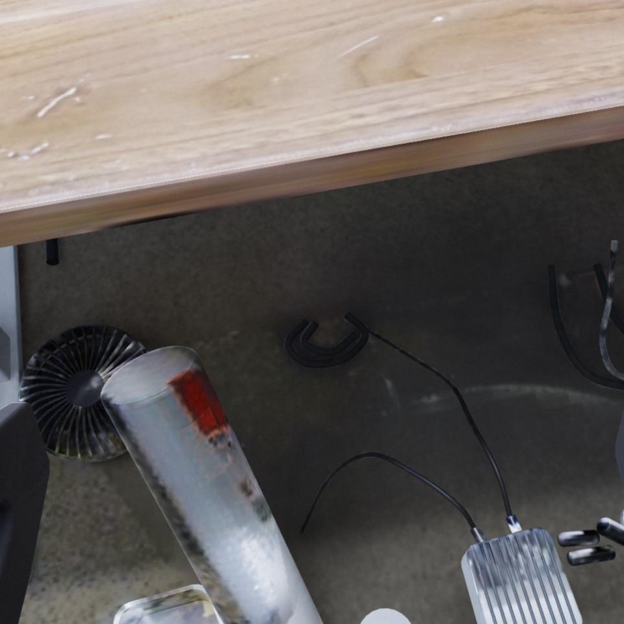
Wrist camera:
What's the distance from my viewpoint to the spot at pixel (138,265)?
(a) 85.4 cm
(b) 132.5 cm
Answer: (b)
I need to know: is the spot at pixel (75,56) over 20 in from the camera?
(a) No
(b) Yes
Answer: (a)
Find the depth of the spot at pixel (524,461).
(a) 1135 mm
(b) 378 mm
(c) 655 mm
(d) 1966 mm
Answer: (a)
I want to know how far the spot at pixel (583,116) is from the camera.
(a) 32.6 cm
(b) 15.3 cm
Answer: (a)
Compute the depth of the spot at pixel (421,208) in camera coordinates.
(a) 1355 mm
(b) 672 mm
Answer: (a)
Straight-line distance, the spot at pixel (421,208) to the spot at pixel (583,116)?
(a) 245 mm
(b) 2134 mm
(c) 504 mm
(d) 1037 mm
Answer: (d)
